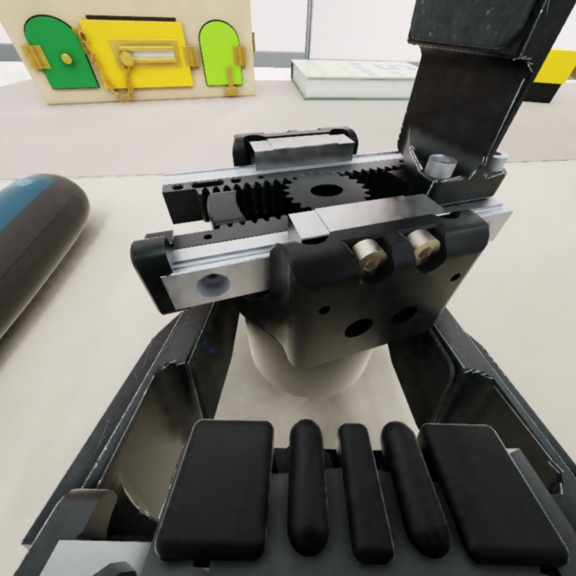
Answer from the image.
Prompt: What's the fingertip-to-target distance if the target is the wooden toy lock box at (203, 39) in centimeters?
Response: 44.9

